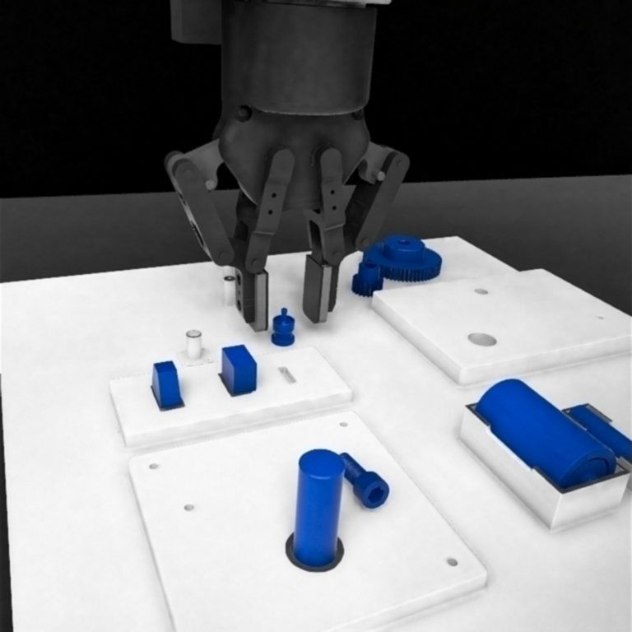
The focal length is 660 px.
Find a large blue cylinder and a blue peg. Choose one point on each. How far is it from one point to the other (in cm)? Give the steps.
Large blue cylinder: at (513, 409), depth ≈ 29.8 cm
Blue peg: at (313, 472), depth ≈ 22.1 cm
Offset across the image ≈ 9.1 cm
Depth offset = 29.8 − 22.1 = 7.7 cm
Straight-line distance = √(offset across the image² + depth offset²) = √(9.1² + 7.7²) = 11.9 cm
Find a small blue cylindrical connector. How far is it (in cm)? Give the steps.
Position in the image: (284, 326)
Opposite edges: (282, 307), (282, 346)
Size in the image = 346 − 307 = 39 px
True size ≈ 2.4 cm
Depth = focal length × true size ÷ size in the image = 660 × 2.4 ÷ 39 = 40.6 cm
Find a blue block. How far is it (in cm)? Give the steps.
Position in the image: (161, 388)
Opposite edges: (162, 362), (168, 406)
Size in the image = √((168 − 162)² + (406 − 362)²) = 44 px
True size ≈ 2.2 cm
Depth = focal length × true size ÷ size in the image = 660 × 2.2 ÷ 44 = 33.0 cm
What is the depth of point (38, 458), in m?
0.292
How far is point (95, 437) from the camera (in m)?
0.308
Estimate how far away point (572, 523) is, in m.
0.276
